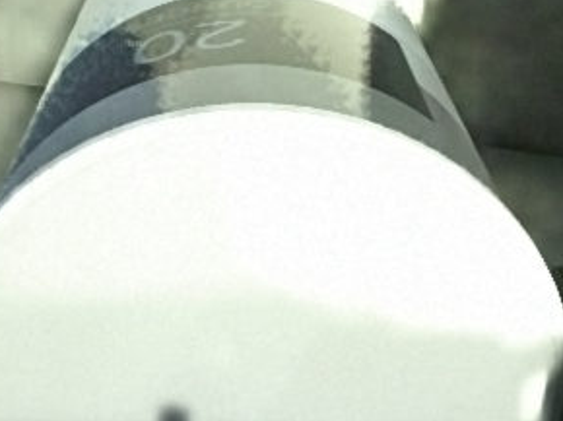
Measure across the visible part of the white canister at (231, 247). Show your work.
Actual size ~ 7.1 cm
Opposite edges: (19, 146), (562, 405)
Size in pixels = sqrt((562 - 19)**2 + (405 - 146)**2) = 602 px
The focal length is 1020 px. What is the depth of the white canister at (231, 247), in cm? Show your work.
Depth = focal length * actual size / size in pixels = 1020 * 7.1 / 602 = 12.0 cm
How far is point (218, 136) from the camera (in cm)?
10.6
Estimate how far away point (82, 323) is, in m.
0.115
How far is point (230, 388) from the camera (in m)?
0.119
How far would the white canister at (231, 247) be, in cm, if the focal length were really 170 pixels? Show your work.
Depth = focal length * actual size / size in pixels = 170 * 7.1 / 602 = 2.0 cm
